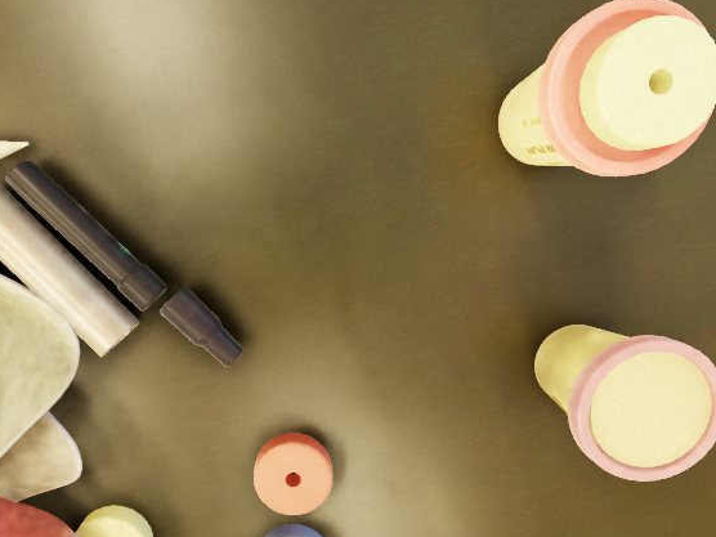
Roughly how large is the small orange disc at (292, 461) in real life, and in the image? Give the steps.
True size ≈ 3.8 cm
Edges: (292, 433), (292, 515)
Size in the image = 515 − 433 = 82 px
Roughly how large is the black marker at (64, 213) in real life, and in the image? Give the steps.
True size ≈ 7.9 cm
Edges: (14, 167), (156, 299)
Size in the image = √((156 − 14)² + (299 − 167)²) = 194 px
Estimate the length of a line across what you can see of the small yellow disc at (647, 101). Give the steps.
True size ≈ 3.7 cm
Edges: (647, 18), (647, 149)
Size in the image = 149 − 18 = 131 px
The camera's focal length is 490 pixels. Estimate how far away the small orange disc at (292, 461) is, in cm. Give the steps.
Depth = focal length × true size ÷ size in the image = 490 × 3.8 ÷ 82 = 22.7 cm
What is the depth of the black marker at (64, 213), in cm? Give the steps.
Depth = focal length × true size ÷ size in the image = 490 × 7.9 ÷ 194 = 20.0 cm
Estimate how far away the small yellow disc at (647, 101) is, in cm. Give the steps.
Depth = focal length × true size ÷ size in the image = 490 × 3.7 ÷ 131 = 13.8 cm
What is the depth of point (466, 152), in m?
0.21
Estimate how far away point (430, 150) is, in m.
0.21
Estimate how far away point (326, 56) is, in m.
0.21
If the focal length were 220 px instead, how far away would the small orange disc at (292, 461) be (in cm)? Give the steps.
Depth = focal length × true size ÷ size in the image = 220 × 3.8 ÷ 82 = 10.2 cm
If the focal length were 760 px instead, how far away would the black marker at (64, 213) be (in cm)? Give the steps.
Depth = focal length × true size ÷ size in the image = 760 × 7.9 ÷ 194 = 30.9 cm
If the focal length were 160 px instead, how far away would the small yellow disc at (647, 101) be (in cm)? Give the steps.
Depth = focal length × true size ÷ size in the image = 160 × 3.7 ÷ 131 = 4.5 cm
